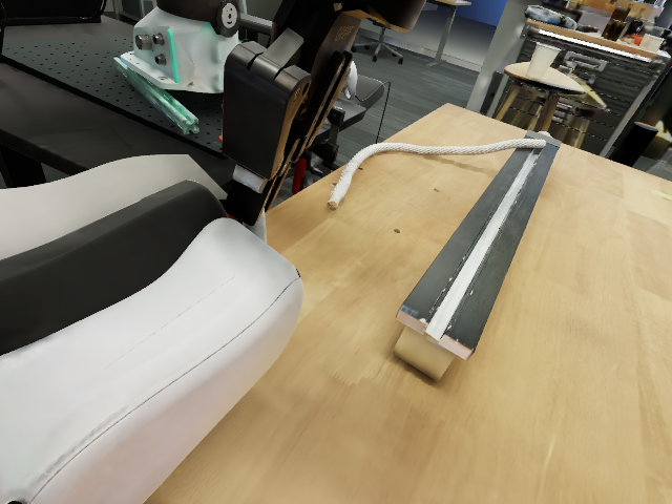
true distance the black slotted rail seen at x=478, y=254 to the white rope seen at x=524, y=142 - 379 mm
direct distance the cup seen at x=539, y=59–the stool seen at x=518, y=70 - 107 mm
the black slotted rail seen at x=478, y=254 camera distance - 421 mm
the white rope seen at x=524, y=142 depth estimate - 685 mm
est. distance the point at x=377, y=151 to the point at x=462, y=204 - 187 mm
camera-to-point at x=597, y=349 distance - 410 mm
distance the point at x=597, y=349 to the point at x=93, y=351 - 467 mm
